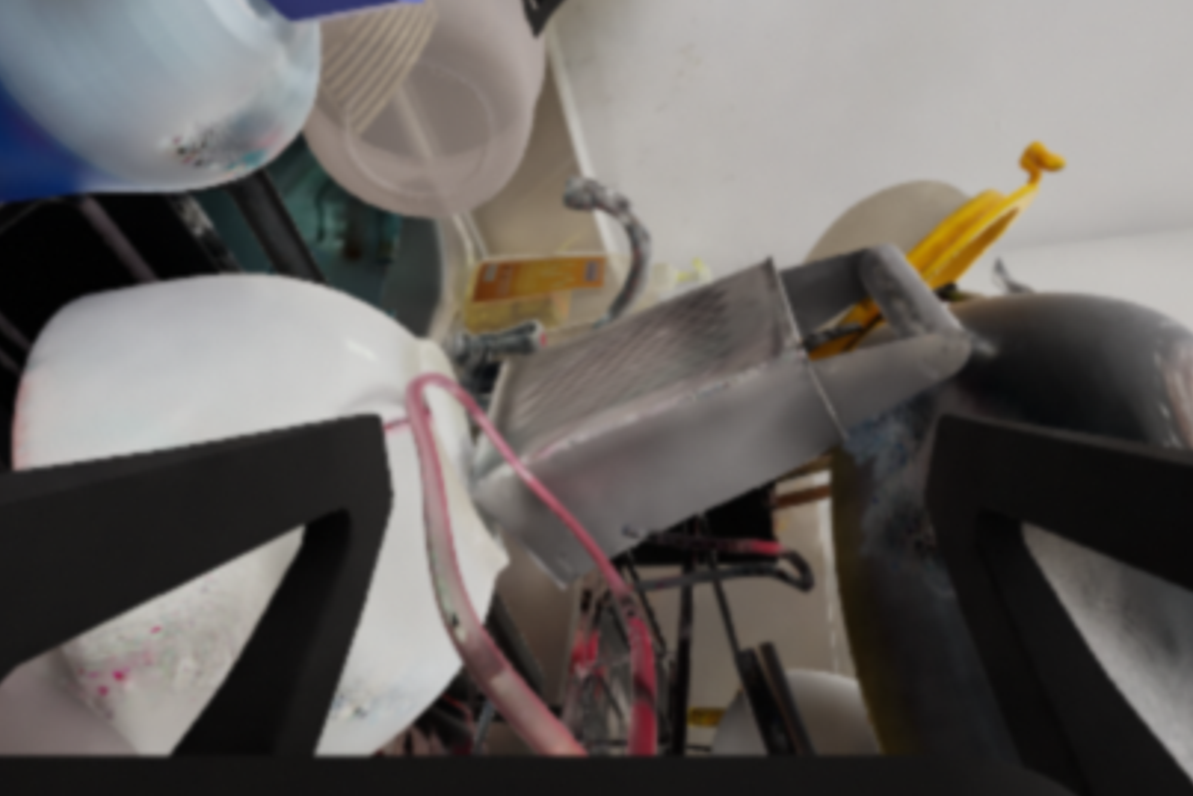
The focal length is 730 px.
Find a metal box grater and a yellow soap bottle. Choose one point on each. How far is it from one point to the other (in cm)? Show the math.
Metal box grater: at (711, 406), depth ≈ 23.1 cm
Yellow soap bottle: at (534, 279), depth ≈ 77.8 cm
Offset in the image plane ≈ 16.9 cm
Depth offset = 77.8 - 23.1 = 54.7 cm
Distance = √(offset in the image plane² + depth offset²) = √(16.9² + 54.7²) = 57.3 cm
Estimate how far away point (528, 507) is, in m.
0.248
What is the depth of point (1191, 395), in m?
0.238
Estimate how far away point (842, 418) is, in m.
0.239
